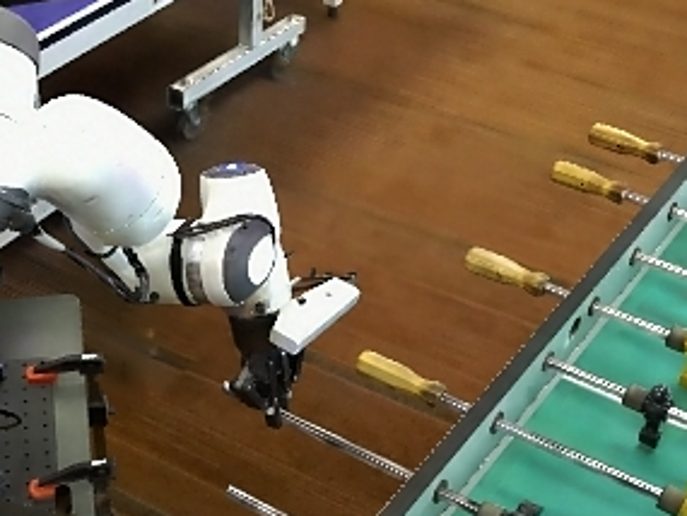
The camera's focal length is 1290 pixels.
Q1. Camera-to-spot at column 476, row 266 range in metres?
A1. About 1.93 m.

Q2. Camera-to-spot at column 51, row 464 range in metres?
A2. About 1.61 m.

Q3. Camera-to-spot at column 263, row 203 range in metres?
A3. About 1.49 m.

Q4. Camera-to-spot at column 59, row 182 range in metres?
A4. About 1.13 m.

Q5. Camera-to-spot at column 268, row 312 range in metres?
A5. About 1.54 m.

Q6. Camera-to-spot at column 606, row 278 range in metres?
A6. About 1.89 m.

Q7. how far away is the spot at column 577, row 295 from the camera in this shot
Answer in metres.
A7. About 1.84 m.

